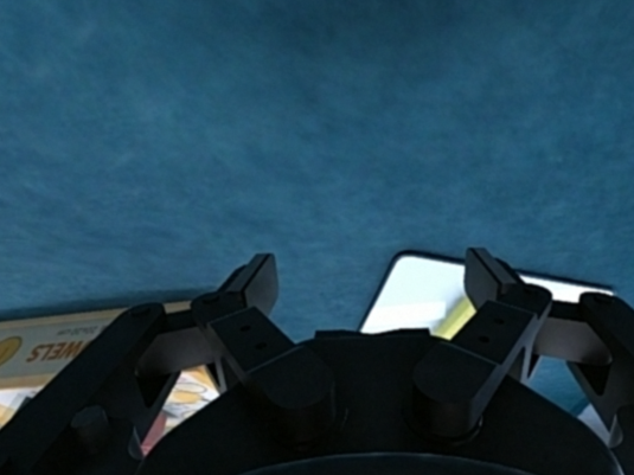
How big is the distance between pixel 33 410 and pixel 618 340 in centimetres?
12.8

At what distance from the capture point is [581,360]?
8.7cm

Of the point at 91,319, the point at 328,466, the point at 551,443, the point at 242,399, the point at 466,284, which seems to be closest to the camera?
the point at 328,466

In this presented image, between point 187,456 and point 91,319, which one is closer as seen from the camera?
point 187,456

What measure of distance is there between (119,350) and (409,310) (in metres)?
0.271

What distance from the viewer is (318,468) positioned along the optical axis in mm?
28

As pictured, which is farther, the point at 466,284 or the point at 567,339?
the point at 466,284

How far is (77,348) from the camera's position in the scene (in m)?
0.337

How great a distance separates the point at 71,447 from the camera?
7.1 cm

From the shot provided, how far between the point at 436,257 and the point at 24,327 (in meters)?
0.408

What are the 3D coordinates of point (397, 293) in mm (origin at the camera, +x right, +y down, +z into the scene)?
(79, 55, 297)

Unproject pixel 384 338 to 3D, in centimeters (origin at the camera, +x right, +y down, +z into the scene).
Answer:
(1.9, 2.7, 8.3)

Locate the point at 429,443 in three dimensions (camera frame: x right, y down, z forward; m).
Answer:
(0.020, 0.036, 0.054)

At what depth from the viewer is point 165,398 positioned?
105 millimetres

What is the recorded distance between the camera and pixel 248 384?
0.069 meters

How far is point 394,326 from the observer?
339 millimetres

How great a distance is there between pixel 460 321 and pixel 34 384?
0.368m

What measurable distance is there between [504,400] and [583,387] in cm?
4.8

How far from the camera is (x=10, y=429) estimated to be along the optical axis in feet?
0.233

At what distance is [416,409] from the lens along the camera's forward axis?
5.7cm

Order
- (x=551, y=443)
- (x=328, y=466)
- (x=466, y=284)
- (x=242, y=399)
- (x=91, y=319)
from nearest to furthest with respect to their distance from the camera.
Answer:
(x=328, y=466) → (x=551, y=443) → (x=242, y=399) → (x=466, y=284) → (x=91, y=319)

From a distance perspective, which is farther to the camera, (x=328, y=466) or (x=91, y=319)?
(x=91, y=319)

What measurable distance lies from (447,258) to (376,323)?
0.382 feet
